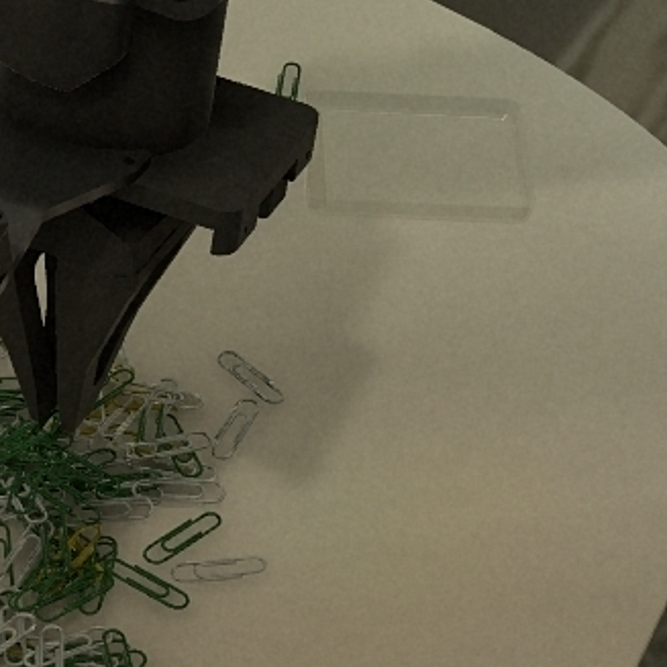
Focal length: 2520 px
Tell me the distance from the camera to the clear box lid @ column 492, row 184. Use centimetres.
about 90.3 centimeters
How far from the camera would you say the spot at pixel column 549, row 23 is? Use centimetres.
about 200.2 centimeters
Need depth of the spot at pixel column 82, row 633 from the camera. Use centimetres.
about 73.6 centimeters
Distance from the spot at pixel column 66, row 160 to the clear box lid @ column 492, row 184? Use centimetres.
about 30.7 centimeters
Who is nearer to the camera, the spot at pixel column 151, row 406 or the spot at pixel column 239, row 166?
the spot at pixel column 239, row 166
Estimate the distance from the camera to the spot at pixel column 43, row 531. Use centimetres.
about 76.0 centimeters
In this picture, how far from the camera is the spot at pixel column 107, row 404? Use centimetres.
about 80.5 centimeters
